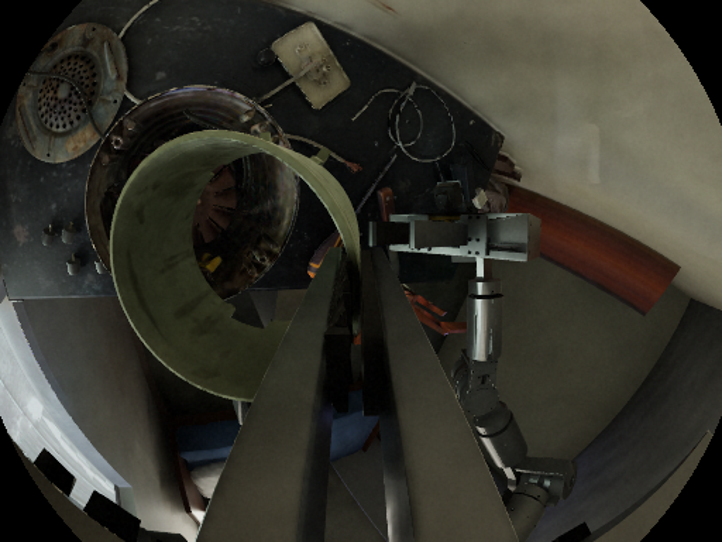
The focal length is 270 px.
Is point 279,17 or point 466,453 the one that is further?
point 279,17

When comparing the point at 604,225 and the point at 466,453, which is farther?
the point at 604,225

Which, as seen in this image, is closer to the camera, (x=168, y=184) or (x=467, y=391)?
(x=168, y=184)

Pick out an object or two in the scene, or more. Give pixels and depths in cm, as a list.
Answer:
- pale green ring [137, 233]: 8.3 cm
- brown handled knife [381, 195]: 45.2 cm
- rusty perforated base plate [100, 115]: 16.6 cm
- cream socket plate [289, 54]: 26.6 cm
- white cable [409, 93]: 37.9 cm

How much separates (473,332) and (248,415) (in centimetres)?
47.2

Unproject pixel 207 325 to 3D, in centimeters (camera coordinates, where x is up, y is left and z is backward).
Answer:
(-2.8, 8.0, -12.2)

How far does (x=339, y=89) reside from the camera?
33.0 centimetres

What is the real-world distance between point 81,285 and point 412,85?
23.63 inches

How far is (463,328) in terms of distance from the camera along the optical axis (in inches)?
51.96

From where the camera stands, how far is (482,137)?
53.2 cm

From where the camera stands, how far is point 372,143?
0.410 m

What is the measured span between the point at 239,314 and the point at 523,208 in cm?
167.5

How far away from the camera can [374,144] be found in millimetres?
413

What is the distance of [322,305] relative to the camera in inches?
1.88

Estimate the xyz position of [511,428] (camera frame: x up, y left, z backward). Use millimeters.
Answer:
(-356, -340, -467)

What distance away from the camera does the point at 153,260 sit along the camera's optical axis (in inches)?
3.86

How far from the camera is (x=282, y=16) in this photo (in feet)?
0.750

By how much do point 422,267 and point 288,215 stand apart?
44.9 centimetres
